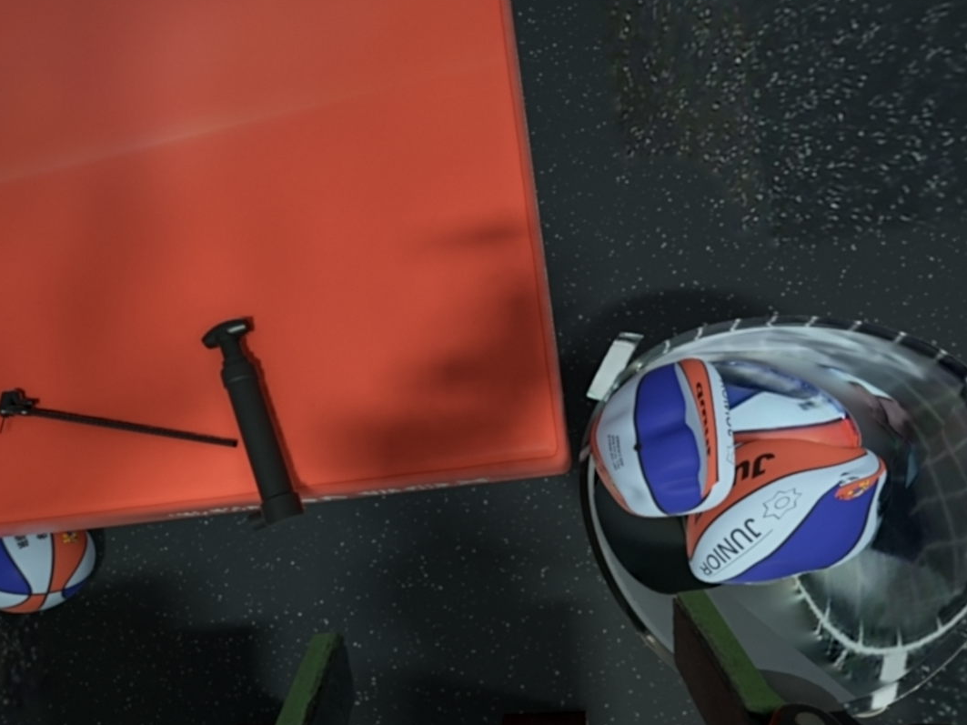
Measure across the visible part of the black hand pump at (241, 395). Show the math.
Real size ≈ 21.4 cm
Endpoints: (220, 322), (279, 525)
Size in the image = √((279 − 220)² + (525 − 322)²) = 211 px
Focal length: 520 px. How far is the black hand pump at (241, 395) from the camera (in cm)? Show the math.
Distance from the camera = focal length × real size / size in the image = 520 × 21.4 / 211 = 52.7 cm
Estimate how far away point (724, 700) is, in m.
0.107
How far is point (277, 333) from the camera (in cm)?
54.1
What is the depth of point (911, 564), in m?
0.538
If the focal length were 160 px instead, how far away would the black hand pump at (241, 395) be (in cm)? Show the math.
Distance from the camera = focal length × real size / size in the image = 160 × 21.4 / 211 = 16.2 cm
